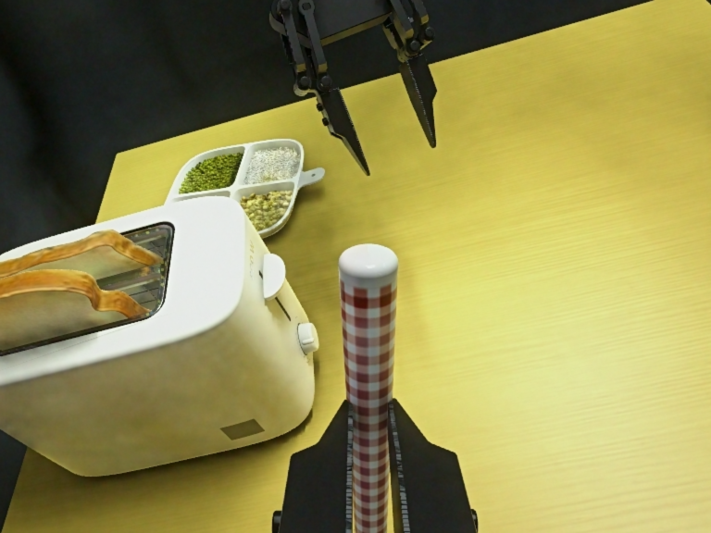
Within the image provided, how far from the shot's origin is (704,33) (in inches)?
26.66

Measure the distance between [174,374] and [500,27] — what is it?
3.959 feet

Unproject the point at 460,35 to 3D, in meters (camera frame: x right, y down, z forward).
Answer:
(0.230, -0.506, 1.280)

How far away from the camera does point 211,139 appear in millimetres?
800

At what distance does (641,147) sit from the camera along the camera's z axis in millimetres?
586

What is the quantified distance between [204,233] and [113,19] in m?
0.76

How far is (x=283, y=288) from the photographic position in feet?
1.53

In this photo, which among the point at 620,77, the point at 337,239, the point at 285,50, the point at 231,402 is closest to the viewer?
the point at 285,50

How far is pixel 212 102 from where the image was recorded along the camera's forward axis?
1.24m

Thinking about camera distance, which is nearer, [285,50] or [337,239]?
[285,50]

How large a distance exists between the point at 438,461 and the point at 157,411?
33.5cm

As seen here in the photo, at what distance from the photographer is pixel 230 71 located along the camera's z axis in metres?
1.19

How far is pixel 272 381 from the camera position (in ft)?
1.38

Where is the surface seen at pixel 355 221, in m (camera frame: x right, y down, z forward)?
(0.000, -0.048, 0.621)

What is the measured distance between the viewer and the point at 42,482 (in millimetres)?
508

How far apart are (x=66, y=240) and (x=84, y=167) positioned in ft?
3.27

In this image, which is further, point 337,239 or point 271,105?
point 271,105

